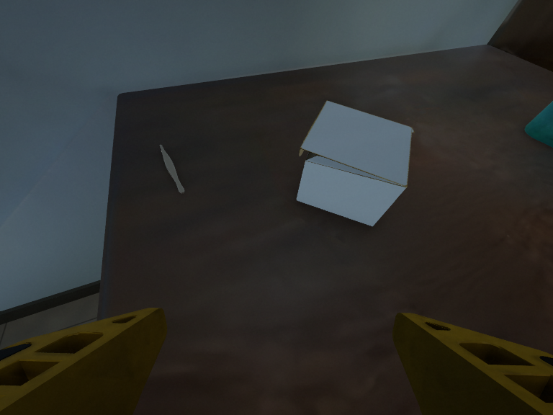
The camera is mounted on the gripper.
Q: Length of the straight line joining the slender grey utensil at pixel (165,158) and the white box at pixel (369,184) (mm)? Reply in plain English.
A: Looks like 241mm.
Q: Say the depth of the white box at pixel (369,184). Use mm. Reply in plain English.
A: Roughly 186mm.
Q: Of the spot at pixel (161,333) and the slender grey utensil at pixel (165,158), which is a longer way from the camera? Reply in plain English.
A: The slender grey utensil at pixel (165,158) lies farther out.
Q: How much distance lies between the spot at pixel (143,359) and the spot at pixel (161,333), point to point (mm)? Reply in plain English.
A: About 11mm apart.
